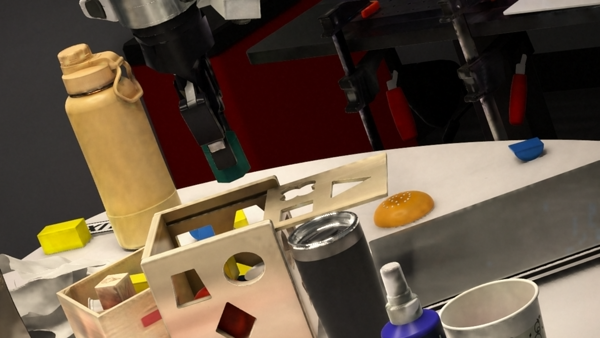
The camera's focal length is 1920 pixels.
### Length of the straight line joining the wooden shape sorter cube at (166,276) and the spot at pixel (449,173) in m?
0.48 m.

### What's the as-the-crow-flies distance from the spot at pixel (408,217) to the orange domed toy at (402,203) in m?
0.02 m.

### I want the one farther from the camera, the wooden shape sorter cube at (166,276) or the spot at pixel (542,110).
The spot at pixel (542,110).

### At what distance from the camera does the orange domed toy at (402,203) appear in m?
2.18 m.

